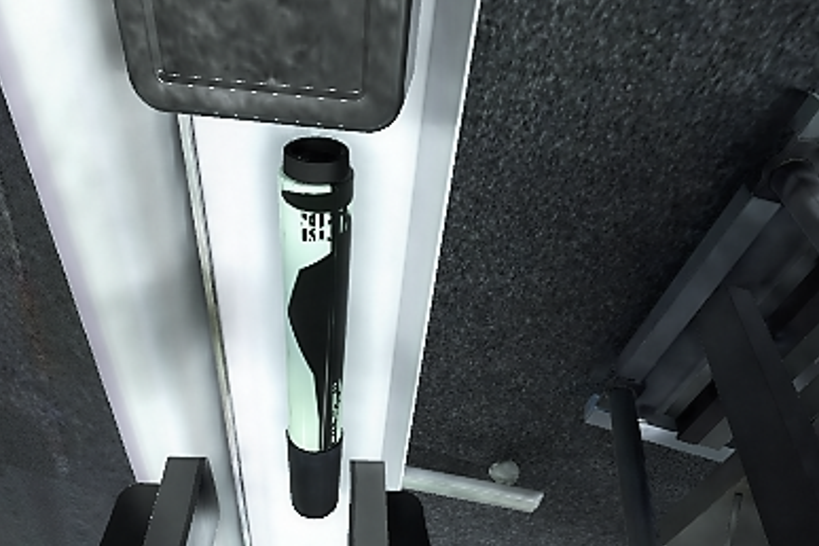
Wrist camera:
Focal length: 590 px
The marker at (316, 403): how wide (centimetres)? Reply in plain English.

Best guess: 1.7 centimetres.

Estimate the distance between the camera and the marker at (316, 403). (in centimetres) Reply in plain English.

17.3 centimetres from the camera.

